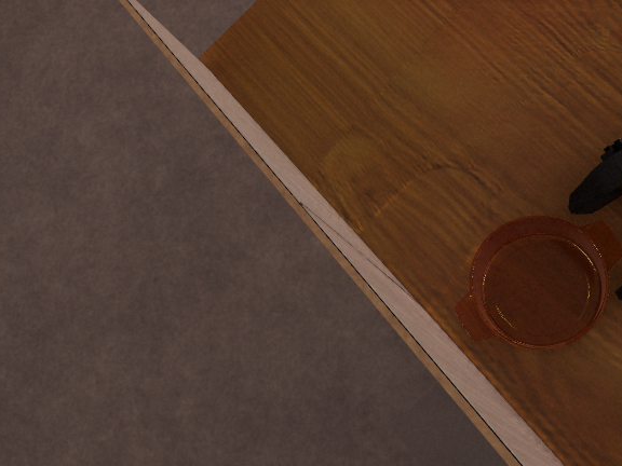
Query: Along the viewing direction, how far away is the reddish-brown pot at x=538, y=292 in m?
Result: 0.511 m
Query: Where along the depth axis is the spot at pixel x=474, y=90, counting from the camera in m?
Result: 0.556 m
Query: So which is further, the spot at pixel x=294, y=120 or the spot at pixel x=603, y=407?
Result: the spot at pixel x=294, y=120
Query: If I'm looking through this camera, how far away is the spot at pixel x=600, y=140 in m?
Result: 0.521 m
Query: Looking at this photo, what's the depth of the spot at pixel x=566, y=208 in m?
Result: 0.519 m
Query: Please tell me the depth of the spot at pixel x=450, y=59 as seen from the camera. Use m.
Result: 0.567 m
